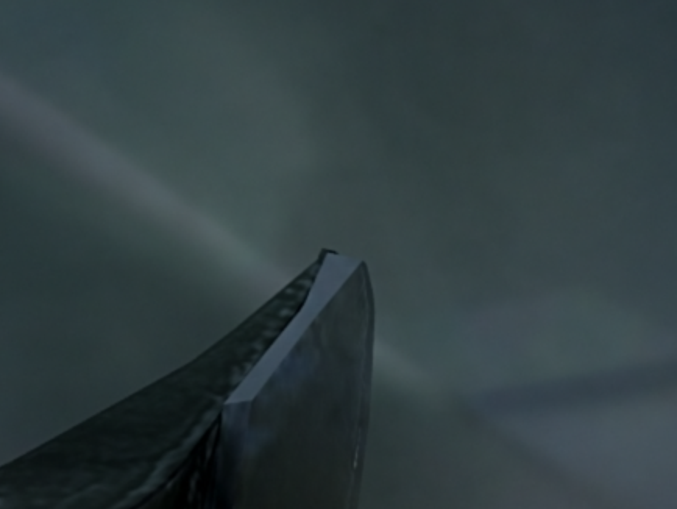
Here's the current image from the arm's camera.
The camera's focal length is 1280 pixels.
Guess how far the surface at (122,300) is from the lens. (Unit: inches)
11.7in
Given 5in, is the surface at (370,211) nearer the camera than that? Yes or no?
no
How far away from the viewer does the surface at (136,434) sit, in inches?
3.8in
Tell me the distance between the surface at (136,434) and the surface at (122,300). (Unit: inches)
8.0in
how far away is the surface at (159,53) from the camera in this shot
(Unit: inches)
10.4in
